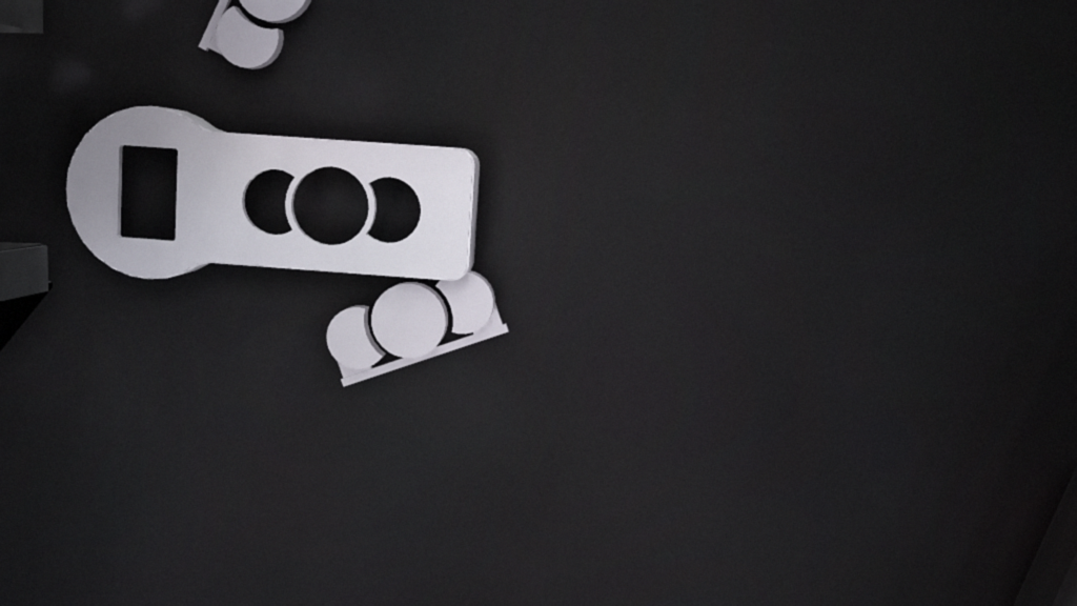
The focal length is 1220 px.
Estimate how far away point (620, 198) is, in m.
0.173
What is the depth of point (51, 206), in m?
0.179
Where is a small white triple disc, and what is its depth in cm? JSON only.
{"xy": [420, 310], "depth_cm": 17.4}
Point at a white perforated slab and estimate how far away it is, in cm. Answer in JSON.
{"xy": [444, 224], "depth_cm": 16.9}
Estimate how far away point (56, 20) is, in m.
0.175
